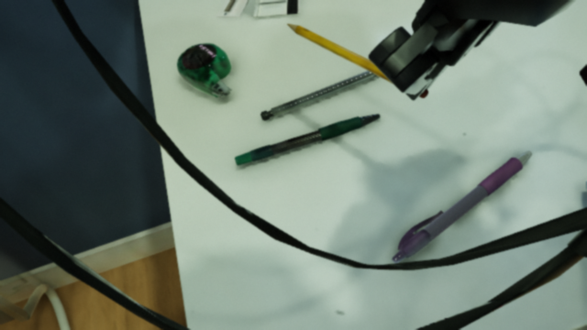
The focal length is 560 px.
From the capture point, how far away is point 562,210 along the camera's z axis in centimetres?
40.3

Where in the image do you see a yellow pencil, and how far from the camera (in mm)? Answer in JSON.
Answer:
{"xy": [323, 41], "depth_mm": 439}

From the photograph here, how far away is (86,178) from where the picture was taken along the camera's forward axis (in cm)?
115.6

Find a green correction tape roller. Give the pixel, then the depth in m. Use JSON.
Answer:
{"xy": [206, 62], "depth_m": 0.561}

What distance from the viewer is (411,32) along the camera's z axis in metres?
0.567

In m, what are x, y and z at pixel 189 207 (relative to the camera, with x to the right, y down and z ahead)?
(-0.088, 0.036, 0.472)

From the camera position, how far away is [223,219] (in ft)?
1.498

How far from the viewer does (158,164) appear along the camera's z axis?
1184 mm

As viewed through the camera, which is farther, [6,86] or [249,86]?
[6,86]

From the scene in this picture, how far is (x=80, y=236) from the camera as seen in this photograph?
1272 millimetres

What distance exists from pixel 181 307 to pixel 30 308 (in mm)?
308

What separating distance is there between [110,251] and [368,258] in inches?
40.77

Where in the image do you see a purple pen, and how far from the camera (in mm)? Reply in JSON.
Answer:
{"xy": [497, 177], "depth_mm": 419}

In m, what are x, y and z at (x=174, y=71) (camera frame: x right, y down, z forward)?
(-0.127, -0.100, 0.600)

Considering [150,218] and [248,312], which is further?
[150,218]

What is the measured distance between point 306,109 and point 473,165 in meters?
0.161

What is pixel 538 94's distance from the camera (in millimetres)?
480

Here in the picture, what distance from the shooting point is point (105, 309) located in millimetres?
1292

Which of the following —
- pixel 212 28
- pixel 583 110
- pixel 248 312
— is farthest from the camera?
pixel 212 28

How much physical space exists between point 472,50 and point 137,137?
76.1 cm
